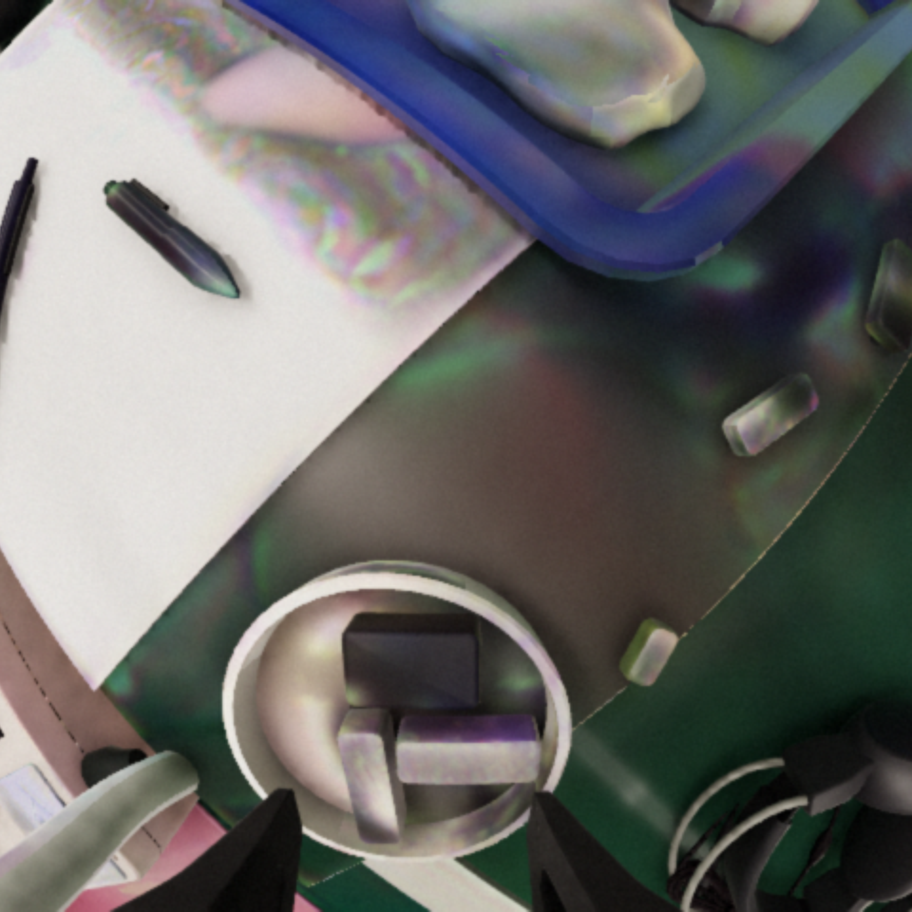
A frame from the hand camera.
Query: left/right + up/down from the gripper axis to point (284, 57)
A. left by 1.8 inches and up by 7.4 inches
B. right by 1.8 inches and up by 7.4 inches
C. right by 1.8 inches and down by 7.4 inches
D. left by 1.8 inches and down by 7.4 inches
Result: A. left by 1.8 inches and up by 7.4 inches
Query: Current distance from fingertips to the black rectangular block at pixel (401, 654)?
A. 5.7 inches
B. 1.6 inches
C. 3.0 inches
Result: B. 1.6 inches
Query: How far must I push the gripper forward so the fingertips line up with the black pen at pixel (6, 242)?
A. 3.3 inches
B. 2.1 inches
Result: A. 3.3 inches
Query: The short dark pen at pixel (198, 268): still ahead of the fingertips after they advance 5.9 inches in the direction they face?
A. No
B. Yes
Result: A. No
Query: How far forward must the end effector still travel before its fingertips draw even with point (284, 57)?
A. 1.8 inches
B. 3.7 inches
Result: B. 3.7 inches
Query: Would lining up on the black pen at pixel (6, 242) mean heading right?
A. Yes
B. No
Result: B. No
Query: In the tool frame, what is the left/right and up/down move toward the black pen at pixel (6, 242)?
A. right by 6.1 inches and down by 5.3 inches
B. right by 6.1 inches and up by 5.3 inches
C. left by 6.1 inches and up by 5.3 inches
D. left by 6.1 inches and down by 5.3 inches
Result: C. left by 6.1 inches and up by 5.3 inches
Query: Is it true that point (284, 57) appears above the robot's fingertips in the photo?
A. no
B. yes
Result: B. yes
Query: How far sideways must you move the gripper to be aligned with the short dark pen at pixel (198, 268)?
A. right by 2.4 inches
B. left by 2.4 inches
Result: B. left by 2.4 inches
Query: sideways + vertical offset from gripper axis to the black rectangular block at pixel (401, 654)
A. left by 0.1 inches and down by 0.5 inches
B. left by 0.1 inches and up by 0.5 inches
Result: B. left by 0.1 inches and up by 0.5 inches
